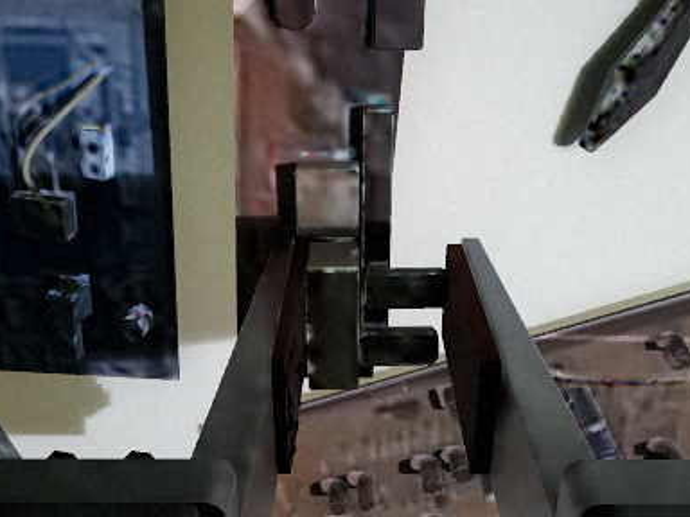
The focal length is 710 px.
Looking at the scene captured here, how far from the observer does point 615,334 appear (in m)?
0.187

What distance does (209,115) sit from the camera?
0.555 ft

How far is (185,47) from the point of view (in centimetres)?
16.3

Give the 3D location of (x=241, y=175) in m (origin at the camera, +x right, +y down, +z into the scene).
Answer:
(-0.020, -0.016, 0.136)

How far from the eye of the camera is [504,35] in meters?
0.160

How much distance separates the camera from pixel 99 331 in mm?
189

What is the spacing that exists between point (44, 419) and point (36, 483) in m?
0.154

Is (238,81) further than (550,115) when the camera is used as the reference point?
No

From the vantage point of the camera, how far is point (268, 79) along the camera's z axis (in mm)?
128

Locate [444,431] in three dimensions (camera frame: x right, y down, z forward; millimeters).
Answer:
(28, 49, 201)

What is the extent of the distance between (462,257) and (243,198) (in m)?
0.044

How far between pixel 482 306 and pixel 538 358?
17 millimetres

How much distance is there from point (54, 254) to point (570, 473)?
147 millimetres

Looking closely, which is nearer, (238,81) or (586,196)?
(238,81)

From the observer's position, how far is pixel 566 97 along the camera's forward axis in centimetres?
16.6

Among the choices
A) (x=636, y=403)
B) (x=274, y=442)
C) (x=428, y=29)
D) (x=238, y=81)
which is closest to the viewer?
(x=274, y=442)

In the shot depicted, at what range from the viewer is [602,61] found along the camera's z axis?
16.2cm
